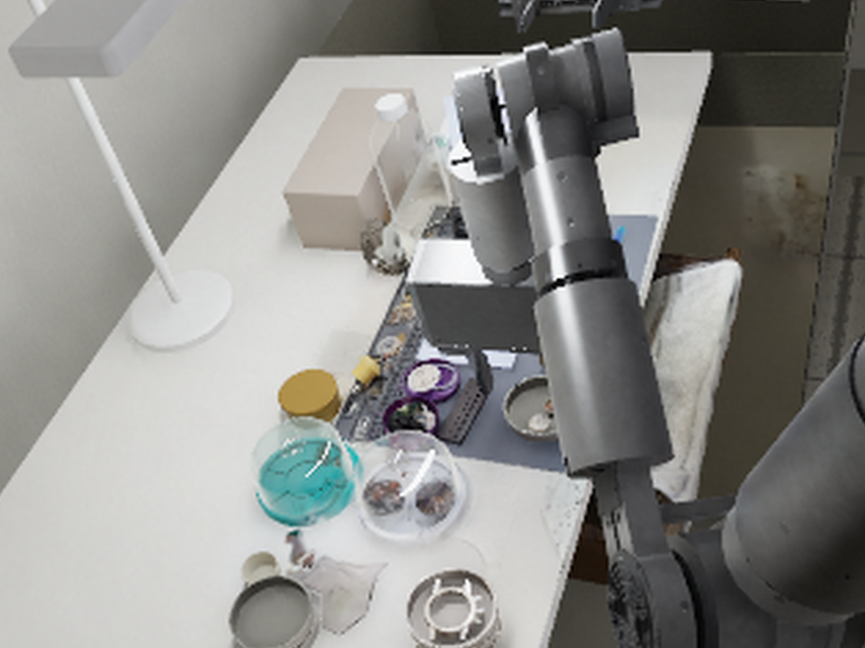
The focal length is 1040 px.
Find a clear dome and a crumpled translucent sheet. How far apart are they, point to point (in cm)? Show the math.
Clear dome: pixel (406, 486), depth ≈ 84.1 cm
Crumpled translucent sheet: pixel (342, 613), depth ≈ 82.8 cm
Offset in the image plane ≈ 11.3 cm
Depth offset = 84.1 - 82.8 = 1.3 cm
Total distance = √(offset in the image plane² + depth offset²) = √(11.3² + 1.3²) = 11.4 cm
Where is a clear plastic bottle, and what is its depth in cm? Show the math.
Location: (411, 172)
Opposite edges: (395, 121), (429, 225)
Span in pixels = √((429 - 395)² + (225 - 121)²) = 109 px
Real span ≈ 12.0 cm
Depth = focal length · real span / span in pixels = 1040 · 12.0 / 109 = 114.5 cm
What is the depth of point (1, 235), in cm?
122.4
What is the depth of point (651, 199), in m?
1.08
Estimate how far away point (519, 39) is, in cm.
184.7
